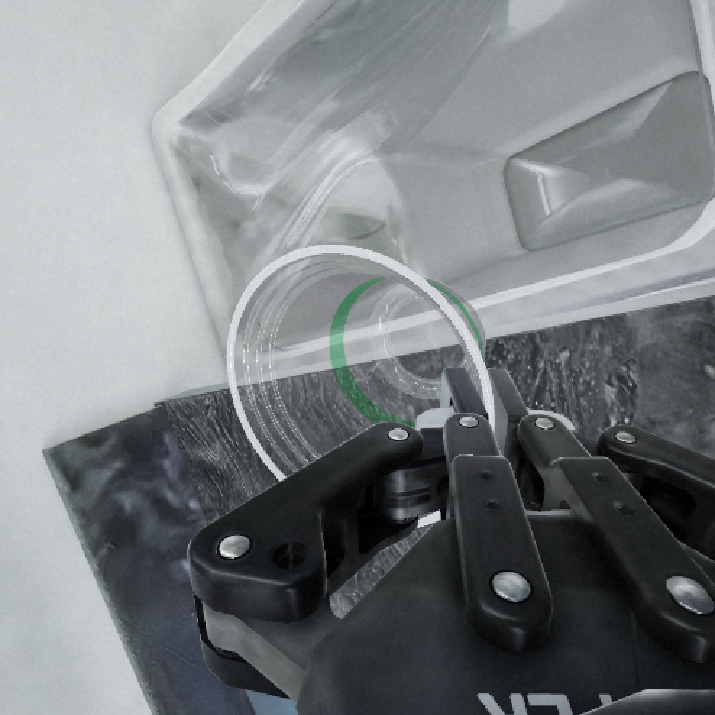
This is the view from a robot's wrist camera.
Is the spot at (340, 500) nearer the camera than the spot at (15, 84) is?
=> Yes.
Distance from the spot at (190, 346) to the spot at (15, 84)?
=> Around 261 mm.
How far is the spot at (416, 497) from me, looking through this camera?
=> Around 119 mm.
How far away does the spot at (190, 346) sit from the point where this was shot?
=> Around 530 mm.
